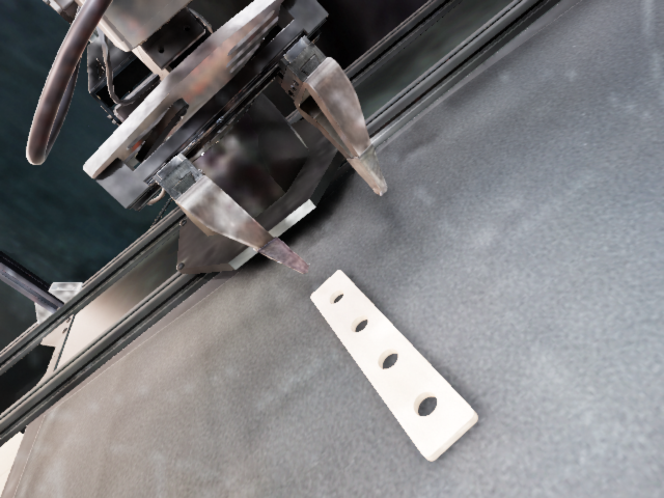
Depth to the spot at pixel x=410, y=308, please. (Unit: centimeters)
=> Its depth is about 27.1 centimetres.
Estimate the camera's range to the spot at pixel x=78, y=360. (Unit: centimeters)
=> Roughly 45.9 centimetres from the viewpoint.
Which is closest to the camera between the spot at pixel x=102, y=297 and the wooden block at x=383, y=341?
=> Pretty sure it's the wooden block at x=383, y=341.
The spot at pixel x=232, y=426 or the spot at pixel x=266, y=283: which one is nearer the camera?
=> The spot at pixel x=232, y=426 is closer.
